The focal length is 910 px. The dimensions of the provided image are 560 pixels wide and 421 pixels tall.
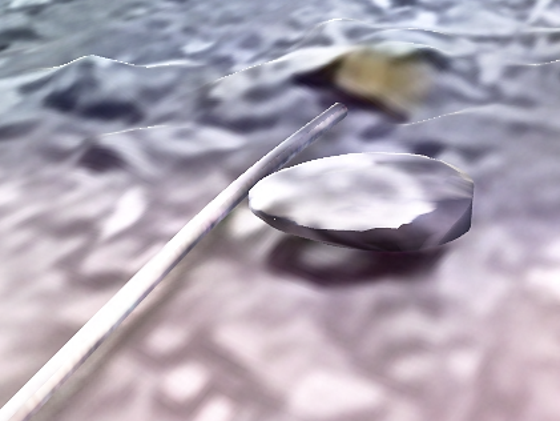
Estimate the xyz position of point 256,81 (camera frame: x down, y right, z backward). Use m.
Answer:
(-0.049, -0.009, -0.342)

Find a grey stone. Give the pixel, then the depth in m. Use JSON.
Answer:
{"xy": [406, 201], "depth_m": 0.218}

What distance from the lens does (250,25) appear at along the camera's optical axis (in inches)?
16.74

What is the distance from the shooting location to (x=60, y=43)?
416 millimetres

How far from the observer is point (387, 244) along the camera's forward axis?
0.229m

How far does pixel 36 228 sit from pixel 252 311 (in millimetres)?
77

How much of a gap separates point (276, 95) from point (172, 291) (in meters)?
0.118

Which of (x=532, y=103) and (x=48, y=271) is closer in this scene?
(x=48, y=271)

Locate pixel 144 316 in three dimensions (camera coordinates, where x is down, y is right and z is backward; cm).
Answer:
(2.6, -3.4, -22.9)

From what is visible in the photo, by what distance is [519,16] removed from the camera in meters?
0.416

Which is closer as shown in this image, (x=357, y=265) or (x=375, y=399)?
(x=375, y=399)

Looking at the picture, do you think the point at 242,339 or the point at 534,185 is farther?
the point at 534,185

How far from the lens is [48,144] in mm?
320

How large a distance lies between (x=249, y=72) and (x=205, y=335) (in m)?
0.155

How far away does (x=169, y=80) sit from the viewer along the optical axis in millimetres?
363

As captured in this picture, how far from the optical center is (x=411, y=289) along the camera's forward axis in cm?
23.5

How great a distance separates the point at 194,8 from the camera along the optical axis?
451 mm

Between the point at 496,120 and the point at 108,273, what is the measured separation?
14.8 cm

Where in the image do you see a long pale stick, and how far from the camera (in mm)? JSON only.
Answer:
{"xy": [55, 376], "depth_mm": 198}
